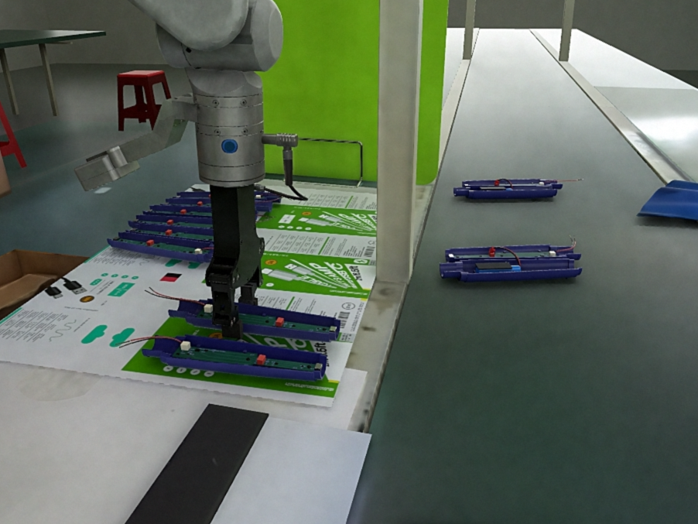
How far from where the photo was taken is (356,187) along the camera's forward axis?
1019mm

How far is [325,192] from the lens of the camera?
38.48 inches

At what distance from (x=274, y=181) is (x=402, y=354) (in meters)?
0.572

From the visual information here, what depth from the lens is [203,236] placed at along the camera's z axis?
2.561 ft

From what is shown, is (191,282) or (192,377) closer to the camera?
(192,377)

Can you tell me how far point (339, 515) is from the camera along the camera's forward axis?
0.388 m

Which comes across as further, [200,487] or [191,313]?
[191,313]

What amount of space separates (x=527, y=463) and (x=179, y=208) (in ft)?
2.049

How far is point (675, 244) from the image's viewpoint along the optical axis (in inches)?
31.83

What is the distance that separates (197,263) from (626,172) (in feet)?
2.757

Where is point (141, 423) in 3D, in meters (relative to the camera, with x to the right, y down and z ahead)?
(-0.168, 0.131, 0.470)

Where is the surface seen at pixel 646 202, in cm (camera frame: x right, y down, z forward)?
(47.4, -9.5, 92.9)

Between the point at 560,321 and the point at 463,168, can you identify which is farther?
the point at 463,168

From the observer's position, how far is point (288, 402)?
494 millimetres

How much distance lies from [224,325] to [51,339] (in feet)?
0.636

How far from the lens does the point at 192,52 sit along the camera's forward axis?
1.458 feet

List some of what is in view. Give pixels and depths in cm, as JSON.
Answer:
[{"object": "blue cloth", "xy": [689, 203], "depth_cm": 90.0}, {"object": "open blue shell", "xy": [528, 272], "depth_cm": 68.9}, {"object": "circuit board shell", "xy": [312, 330], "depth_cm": 55.3}]

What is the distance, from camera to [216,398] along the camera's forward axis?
1.635 ft
